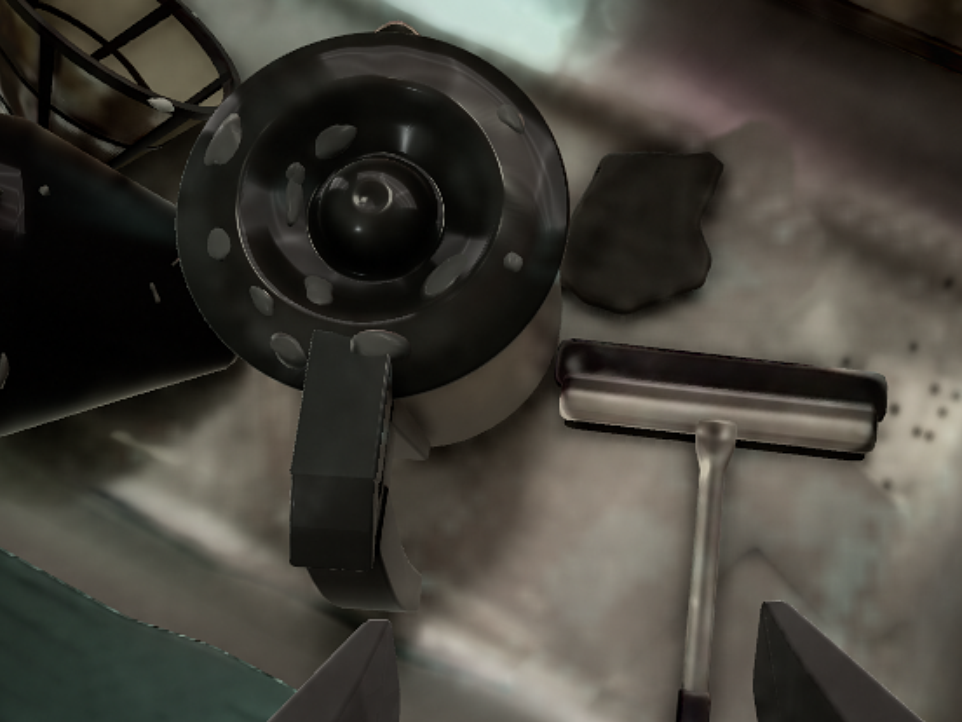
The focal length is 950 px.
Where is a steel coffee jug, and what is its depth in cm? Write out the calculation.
Position in the image: (297, 238)
Edge pixels: (254, 367), (564, 252)
Apparent size = sqrt((564 - 254)^2 + (367 - 252)^2) = 331 px
Physical size ≈ 10.7 cm
Distance from the camera = focal length * physical size / apparent size = 950 * 10.7 / 331 = 30.7 cm
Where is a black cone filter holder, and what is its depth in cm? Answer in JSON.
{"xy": [93, 243], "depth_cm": 35.5}
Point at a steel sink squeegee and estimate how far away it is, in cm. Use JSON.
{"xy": [718, 393], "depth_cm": 42.4}
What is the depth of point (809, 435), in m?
0.419
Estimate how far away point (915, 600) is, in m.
0.407
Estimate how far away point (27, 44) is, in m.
0.379
